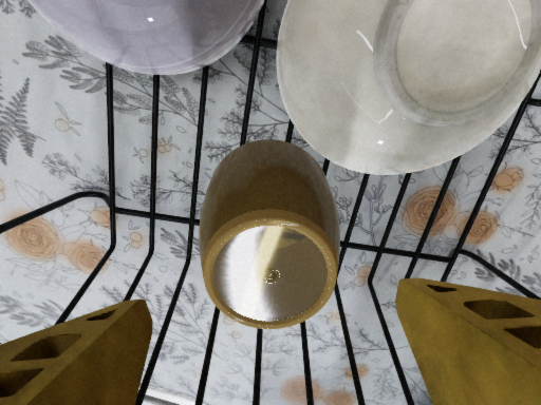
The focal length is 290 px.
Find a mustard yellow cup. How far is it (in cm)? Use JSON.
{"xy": [258, 214], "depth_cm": 9.7}
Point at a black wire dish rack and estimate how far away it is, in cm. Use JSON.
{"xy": [110, 116], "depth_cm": 16.1}
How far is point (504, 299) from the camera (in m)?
0.07
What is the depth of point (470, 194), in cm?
20.8
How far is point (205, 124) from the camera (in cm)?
18.8
